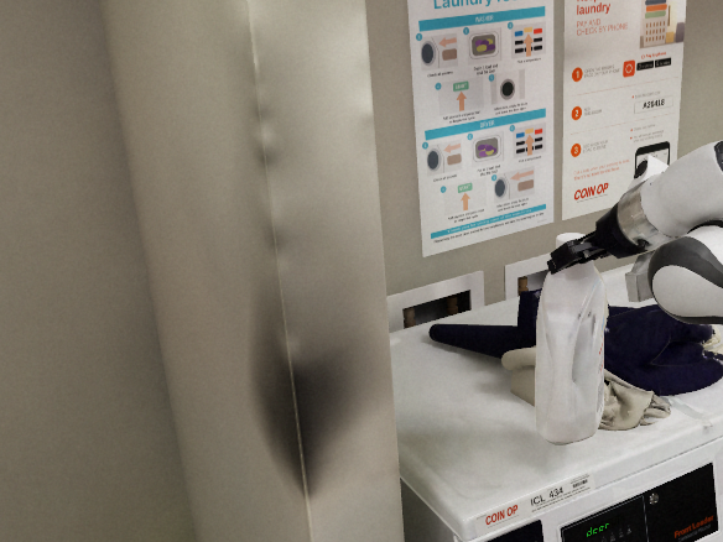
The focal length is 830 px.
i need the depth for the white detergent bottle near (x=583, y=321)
It's roughly 4.0 feet from the lens.
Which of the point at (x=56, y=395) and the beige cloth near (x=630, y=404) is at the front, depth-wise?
The beige cloth near (x=630, y=404) is closest.
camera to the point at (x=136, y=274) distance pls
It's 5.5 feet away.
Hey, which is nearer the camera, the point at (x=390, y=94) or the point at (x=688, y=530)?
The nearer one is the point at (x=688, y=530).
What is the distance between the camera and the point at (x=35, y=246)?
The depth is 5.1 feet.
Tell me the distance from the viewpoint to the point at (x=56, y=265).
Depth: 5.2 feet.
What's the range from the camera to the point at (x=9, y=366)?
The camera is 5.2 feet from the point at (x=9, y=366).
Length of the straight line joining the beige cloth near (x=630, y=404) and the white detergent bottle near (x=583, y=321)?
They're about 1.0 feet apart.
